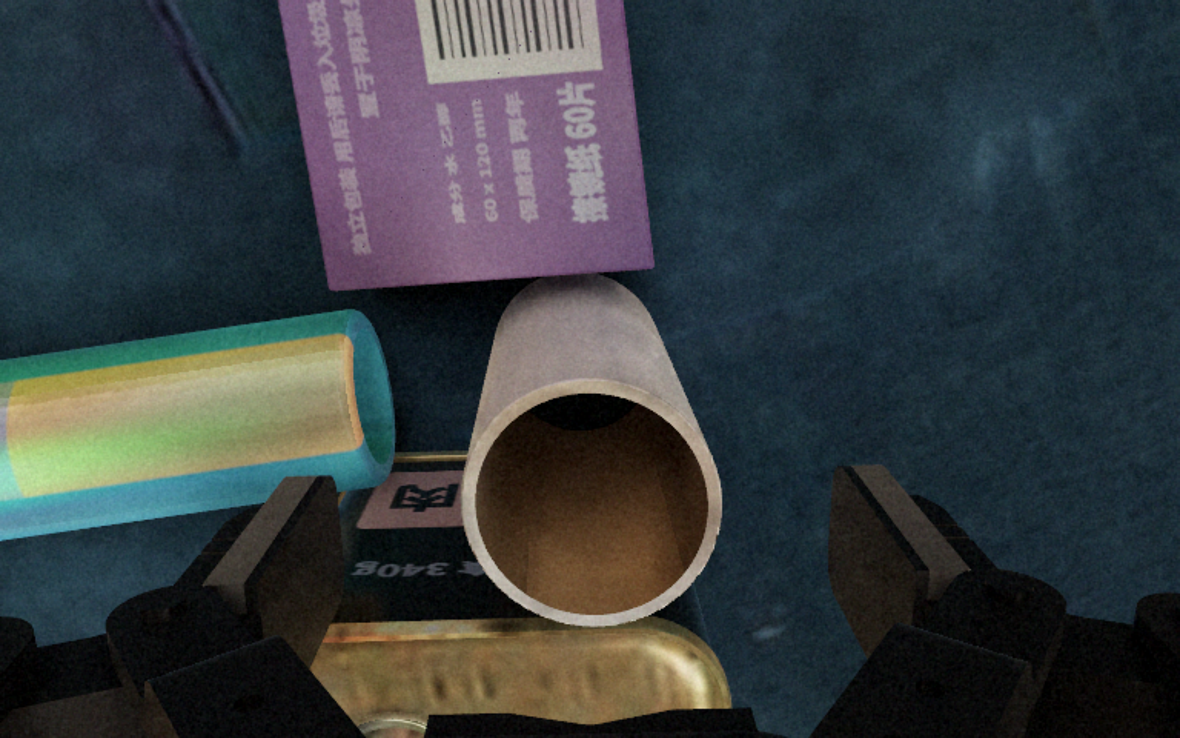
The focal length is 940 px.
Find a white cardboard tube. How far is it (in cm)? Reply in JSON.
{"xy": [615, 512], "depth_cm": 20.7}
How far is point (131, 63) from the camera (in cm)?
23.1
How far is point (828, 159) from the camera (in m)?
0.241
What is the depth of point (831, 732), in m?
0.076
